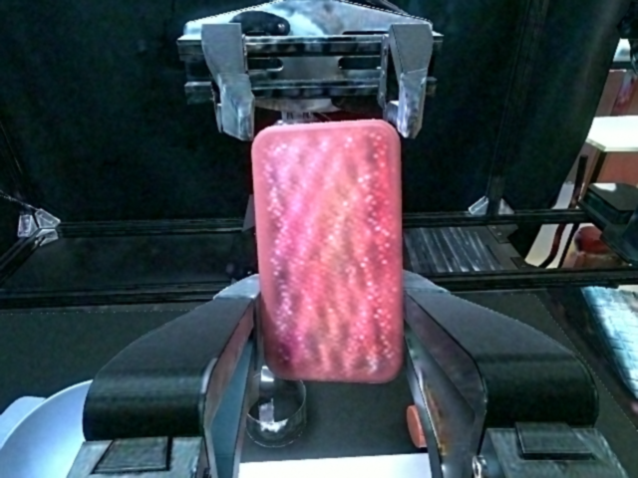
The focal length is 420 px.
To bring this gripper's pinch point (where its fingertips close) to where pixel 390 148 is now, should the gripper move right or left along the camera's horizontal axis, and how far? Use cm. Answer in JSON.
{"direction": "right", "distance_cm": 1.8}

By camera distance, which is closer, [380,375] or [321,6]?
[380,375]

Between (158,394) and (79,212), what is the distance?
71.9cm

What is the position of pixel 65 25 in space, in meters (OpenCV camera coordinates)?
(-0.322, -0.271, 0.527)

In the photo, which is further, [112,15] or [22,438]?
[112,15]

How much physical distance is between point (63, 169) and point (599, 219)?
845mm

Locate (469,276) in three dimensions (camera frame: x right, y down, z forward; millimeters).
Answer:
(203, 50, 561)

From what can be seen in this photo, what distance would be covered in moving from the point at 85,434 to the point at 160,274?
0.557 metres

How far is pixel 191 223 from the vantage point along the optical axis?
675 mm

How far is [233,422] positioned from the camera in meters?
0.105

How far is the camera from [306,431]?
38.6 cm

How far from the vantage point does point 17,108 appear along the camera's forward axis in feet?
1.922

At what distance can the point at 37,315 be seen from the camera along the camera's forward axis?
52.1cm

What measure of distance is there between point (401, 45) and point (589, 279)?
506 mm

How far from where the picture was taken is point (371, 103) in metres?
0.266

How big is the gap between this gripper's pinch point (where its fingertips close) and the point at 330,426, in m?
0.291

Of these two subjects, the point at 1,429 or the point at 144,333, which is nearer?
the point at 1,429

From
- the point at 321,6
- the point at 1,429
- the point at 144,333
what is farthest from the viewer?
the point at 144,333

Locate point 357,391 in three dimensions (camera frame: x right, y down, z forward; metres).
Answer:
(0.039, 0.156, 0.422)

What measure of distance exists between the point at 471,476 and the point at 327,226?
6.8cm

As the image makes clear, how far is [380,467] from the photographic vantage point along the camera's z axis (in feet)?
1.144

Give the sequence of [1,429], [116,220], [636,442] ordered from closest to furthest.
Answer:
[1,429] → [636,442] → [116,220]

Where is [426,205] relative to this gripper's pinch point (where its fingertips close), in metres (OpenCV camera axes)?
(0.191, -0.073, 0.595)

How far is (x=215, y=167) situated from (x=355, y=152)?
60.9 centimetres

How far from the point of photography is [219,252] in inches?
25.16

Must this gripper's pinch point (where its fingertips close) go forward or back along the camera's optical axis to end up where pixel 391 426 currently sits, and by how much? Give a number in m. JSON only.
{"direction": "forward", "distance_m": 0.241}

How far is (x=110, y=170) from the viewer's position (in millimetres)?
654
